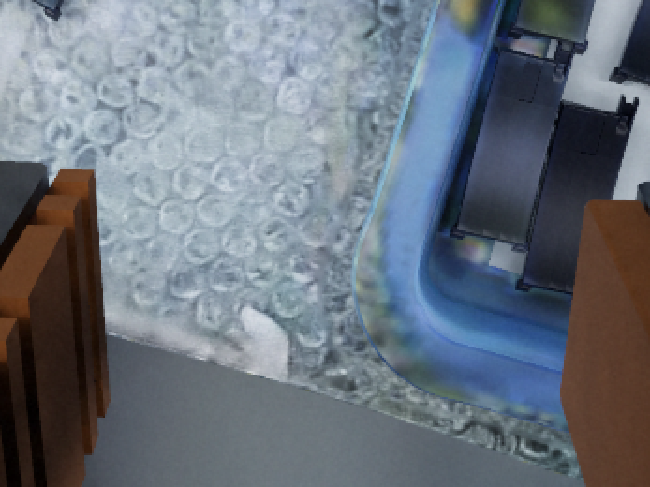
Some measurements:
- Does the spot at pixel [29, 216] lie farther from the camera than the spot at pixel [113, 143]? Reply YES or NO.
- NO
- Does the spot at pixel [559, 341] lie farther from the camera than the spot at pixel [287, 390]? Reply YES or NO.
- NO
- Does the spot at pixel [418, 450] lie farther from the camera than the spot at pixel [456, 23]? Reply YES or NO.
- YES
